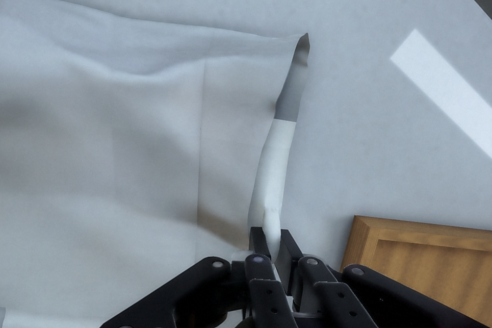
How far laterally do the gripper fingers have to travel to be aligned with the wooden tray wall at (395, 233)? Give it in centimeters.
right 9.5 centimeters
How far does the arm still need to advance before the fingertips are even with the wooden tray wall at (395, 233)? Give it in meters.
0.023 meters
